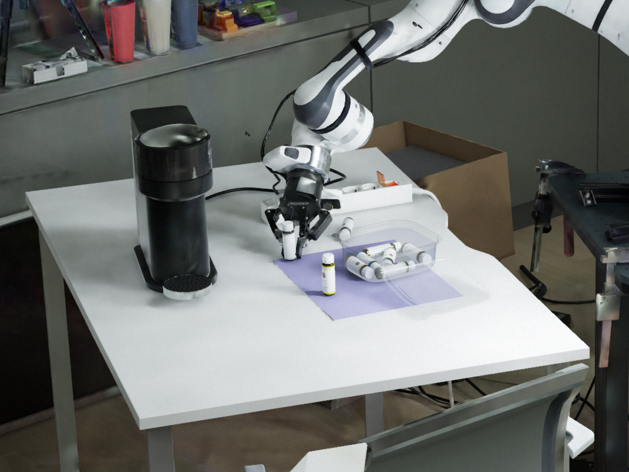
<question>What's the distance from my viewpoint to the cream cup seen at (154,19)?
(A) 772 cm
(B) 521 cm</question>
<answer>(B)</answer>
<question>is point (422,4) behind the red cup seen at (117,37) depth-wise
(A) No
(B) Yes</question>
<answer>(A)</answer>
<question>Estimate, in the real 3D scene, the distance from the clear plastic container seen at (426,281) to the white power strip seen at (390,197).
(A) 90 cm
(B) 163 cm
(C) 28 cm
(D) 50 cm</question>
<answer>(D)</answer>
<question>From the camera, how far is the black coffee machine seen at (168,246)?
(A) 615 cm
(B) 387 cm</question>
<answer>(B)</answer>
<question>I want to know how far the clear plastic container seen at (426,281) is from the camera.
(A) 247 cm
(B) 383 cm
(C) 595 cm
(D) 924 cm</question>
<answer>(B)</answer>
